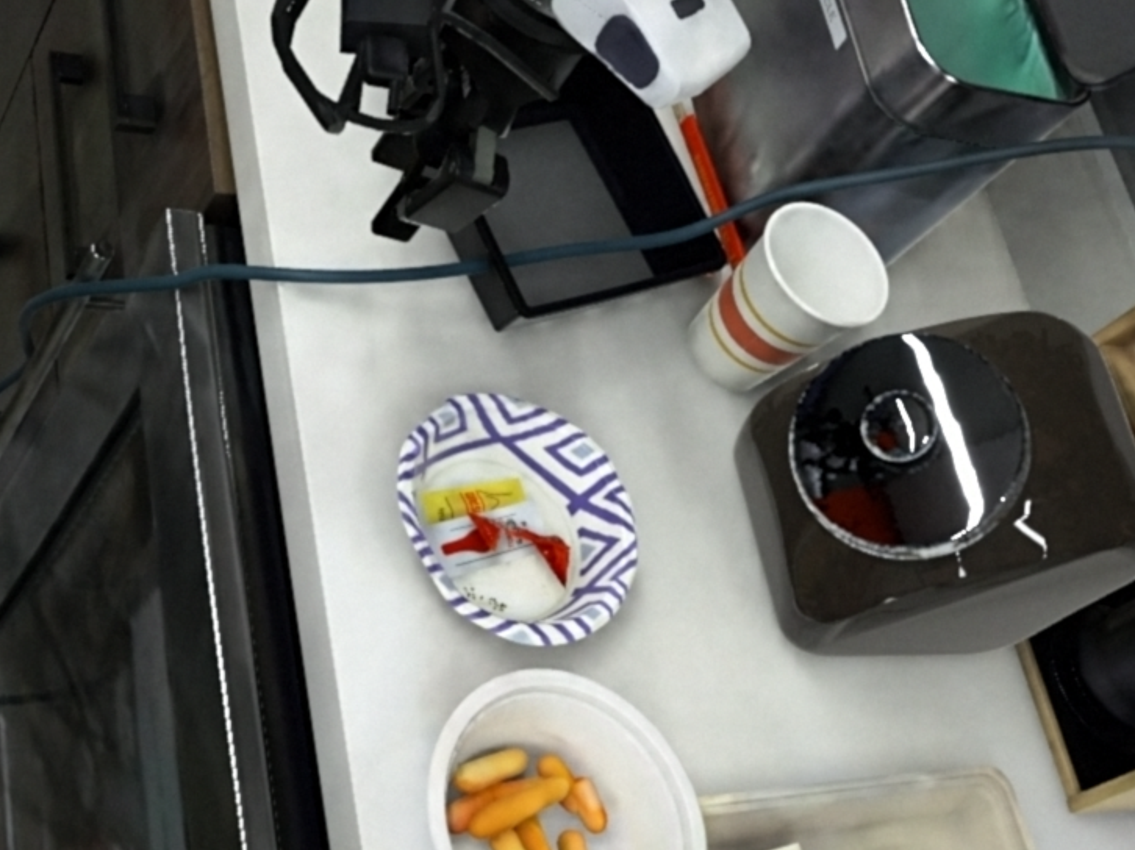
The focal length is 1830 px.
Could a parallel gripper set to 3.4 cm close around the paper cup? Reply YES or NO.
Answer: NO
Could a parallel gripper set to 6.7 cm close around the dark rounded container at (932, 425)? Reply YES or NO.
Answer: NO
Before I go further, how long is the paper cup?
Answer: about 13.3 cm
I'd like the distance from the camera to the thin orange stick at (699, 161).
Answer: about 126.9 cm
Is the patterned bowl at (529, 585) nearer the camera than the appliance door at (91, 632), or is it the reverse?
Answer: the patterned bowl
